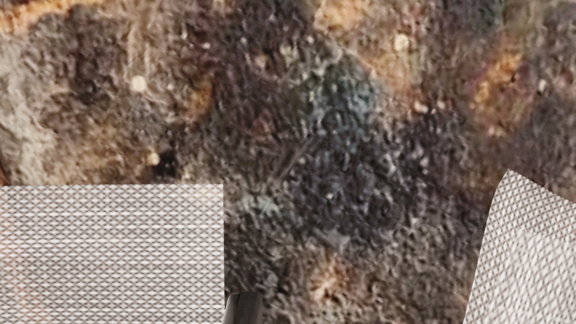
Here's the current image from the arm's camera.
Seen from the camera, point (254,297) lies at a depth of 154mm.
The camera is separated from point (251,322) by 138mm.
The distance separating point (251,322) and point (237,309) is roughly 10mm.
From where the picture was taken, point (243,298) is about 153mm away.
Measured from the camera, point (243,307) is 146mm away.
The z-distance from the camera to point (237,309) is 146mm.
